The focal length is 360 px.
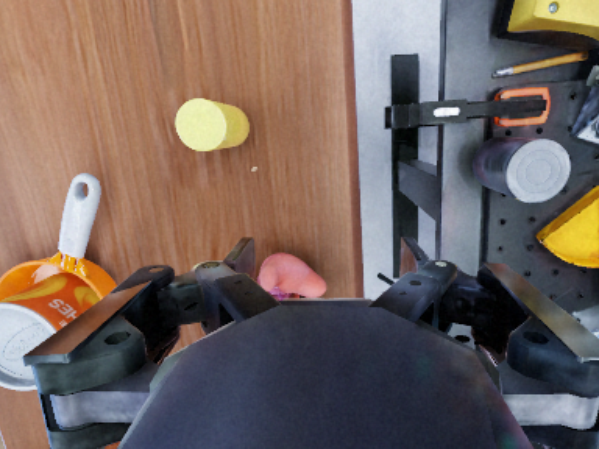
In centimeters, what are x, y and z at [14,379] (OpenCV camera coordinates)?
(-19.8, 10.9, 27.3)

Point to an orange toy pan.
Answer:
(13, 279)

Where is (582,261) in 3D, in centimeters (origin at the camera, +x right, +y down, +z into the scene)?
(24.7, 3.2, 29.8)

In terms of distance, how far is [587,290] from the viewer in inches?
12.41

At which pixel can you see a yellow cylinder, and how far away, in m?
[212, 128], 0.214 m

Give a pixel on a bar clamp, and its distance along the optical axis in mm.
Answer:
[529,113], 274 mm

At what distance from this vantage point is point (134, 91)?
0.27m

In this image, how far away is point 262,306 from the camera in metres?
0.10

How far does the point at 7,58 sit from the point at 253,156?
184 millimetres

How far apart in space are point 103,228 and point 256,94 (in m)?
0.16

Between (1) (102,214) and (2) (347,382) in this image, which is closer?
(2) (347,382)

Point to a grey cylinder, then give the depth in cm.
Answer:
[509,164], 23.4 cm

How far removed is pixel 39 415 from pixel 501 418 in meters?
0.43

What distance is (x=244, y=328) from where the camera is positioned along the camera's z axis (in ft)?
0.20

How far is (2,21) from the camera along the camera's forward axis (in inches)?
10.61

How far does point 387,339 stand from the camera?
52 mm

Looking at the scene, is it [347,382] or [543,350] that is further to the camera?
[543,350]

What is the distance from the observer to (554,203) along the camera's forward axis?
298 millimetres

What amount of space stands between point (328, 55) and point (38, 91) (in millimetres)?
211

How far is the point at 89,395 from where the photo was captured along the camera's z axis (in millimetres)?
91

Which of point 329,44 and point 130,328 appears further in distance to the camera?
point 329,44

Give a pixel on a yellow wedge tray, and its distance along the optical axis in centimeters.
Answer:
[595, 240], 29.8 centimeters
